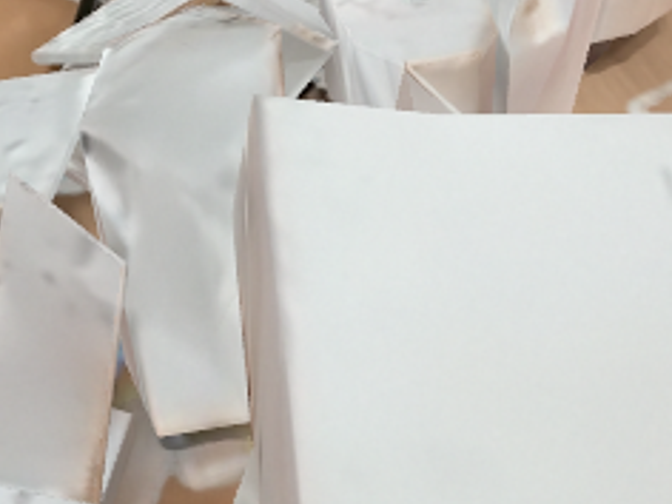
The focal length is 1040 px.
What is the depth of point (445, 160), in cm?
16.3
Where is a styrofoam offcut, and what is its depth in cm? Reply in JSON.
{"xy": [64, 408], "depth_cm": 20.0}
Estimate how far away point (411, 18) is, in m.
0.24
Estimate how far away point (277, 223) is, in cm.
15.4
